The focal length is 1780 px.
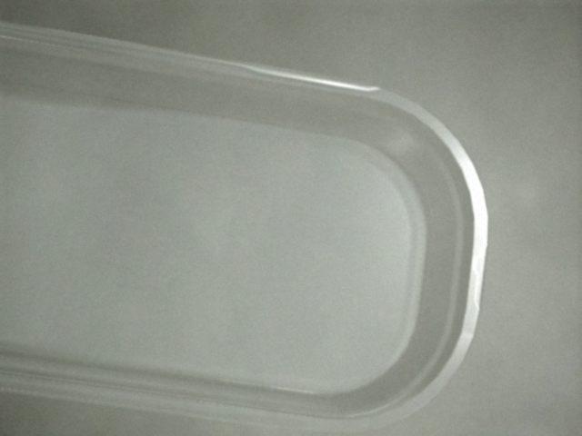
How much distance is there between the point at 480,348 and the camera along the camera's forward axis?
1.991ft

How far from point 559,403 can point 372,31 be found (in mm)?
143

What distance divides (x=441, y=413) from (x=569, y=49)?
0.137 m

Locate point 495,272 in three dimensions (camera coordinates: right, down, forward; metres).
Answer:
(0.070, 0.019, 0.611)

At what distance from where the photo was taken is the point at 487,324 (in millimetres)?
608

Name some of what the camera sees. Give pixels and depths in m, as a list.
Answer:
- clear tray (125, 210): 0.588 m

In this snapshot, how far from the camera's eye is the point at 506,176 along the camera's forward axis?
61.6 cm

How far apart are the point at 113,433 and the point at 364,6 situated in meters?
0.169

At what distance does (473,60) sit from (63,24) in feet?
0.467

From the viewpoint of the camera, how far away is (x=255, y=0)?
607 mm

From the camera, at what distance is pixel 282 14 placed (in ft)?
1.995

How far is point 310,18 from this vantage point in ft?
2.001

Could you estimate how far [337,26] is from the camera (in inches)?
24.06

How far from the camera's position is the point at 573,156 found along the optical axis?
24.47 inches

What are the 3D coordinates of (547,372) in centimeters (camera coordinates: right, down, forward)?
(8.8, 5.3, 61.0)
